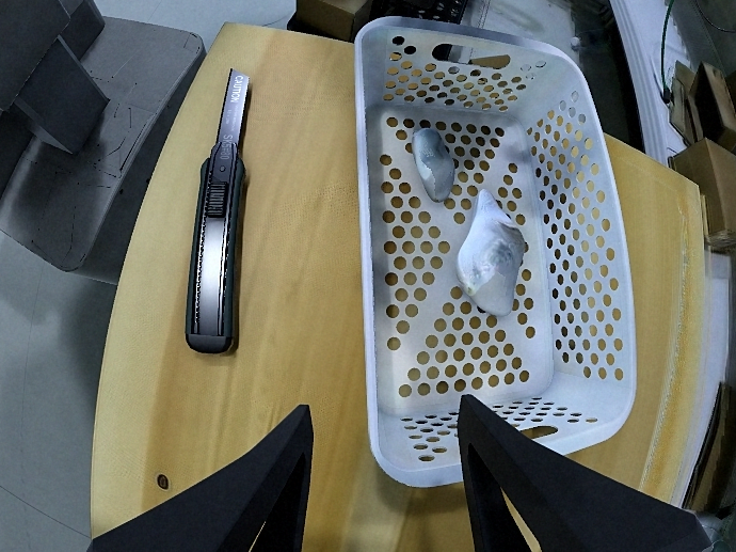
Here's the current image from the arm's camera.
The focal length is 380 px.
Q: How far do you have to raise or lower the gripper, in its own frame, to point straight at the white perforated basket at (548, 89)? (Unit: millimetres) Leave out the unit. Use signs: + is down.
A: -119
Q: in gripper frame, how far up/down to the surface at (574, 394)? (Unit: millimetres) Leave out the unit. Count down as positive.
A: 99
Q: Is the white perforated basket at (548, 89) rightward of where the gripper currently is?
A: yes
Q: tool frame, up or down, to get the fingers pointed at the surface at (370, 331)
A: down
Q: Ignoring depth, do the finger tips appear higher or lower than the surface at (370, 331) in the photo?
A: lower
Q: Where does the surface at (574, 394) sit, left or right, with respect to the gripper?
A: right
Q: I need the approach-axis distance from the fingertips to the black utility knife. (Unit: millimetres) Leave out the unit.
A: 164
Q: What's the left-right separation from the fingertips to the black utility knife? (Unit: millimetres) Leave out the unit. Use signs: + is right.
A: -114
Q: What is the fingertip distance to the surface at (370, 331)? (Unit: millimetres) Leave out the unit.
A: 73
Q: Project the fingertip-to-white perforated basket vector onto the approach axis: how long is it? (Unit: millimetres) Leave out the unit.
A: 216
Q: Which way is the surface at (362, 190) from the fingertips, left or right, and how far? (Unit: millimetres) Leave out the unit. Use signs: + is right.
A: -9
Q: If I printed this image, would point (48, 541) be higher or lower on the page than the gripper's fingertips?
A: lower
